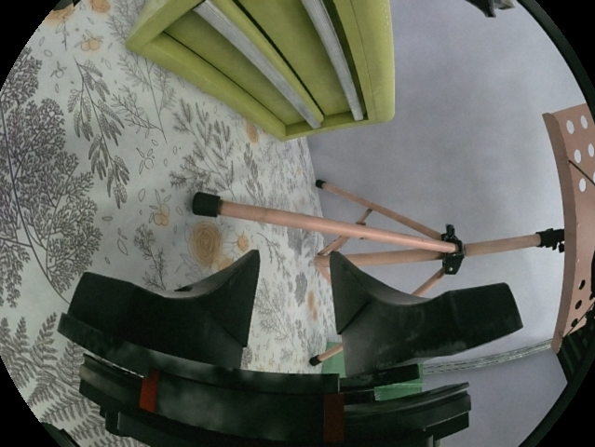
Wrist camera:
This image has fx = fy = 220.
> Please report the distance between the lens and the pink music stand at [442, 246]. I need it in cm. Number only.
23.5
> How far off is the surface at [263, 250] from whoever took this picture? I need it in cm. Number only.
27.8
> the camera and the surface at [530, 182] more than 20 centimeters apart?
yes
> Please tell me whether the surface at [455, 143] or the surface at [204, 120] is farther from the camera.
surface at [455, 143]
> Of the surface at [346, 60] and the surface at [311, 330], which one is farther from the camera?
surface at [311, 330]
